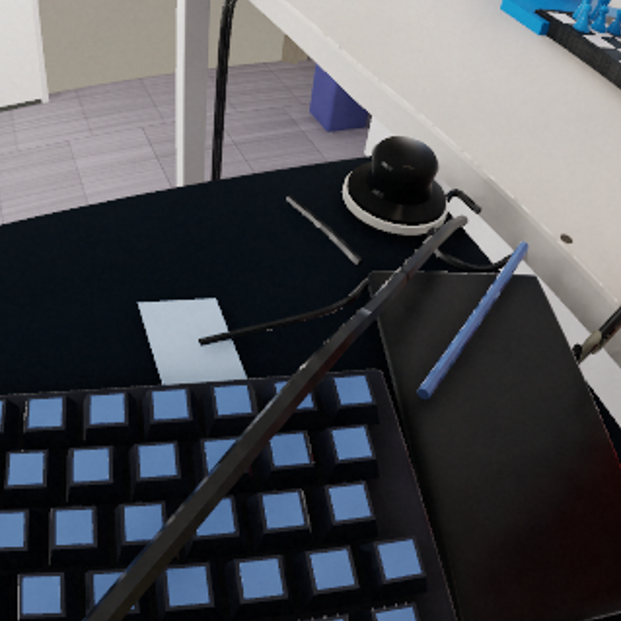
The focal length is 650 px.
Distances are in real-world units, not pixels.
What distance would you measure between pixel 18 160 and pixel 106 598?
1.602 meters

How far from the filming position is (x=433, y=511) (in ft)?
0.631

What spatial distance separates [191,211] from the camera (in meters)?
0.287

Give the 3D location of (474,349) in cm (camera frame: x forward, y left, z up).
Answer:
(24.1, -6.2, -1.4)

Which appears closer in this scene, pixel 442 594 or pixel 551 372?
pixel 442 594

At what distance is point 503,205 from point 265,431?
9.08 inches

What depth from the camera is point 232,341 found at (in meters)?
0.235

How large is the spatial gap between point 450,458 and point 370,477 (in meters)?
0.032

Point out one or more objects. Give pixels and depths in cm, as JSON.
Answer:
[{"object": "black dome", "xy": [398, 183], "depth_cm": 28.3}, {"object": "paper", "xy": [183, 363], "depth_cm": 22.5}]

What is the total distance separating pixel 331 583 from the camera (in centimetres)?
15.8

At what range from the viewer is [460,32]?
462 mm

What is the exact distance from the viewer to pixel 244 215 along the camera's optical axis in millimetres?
290

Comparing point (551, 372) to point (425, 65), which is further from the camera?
point (425, 65)

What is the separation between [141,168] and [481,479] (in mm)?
1441

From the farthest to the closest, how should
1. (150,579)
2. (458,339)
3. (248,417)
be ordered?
(458,339) > (248,417) > (150,579)

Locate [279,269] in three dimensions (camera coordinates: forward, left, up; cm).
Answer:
(26.8, 1.3, 1.7)

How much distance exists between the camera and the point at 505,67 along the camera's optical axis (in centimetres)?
42.7

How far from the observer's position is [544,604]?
0.570 ft
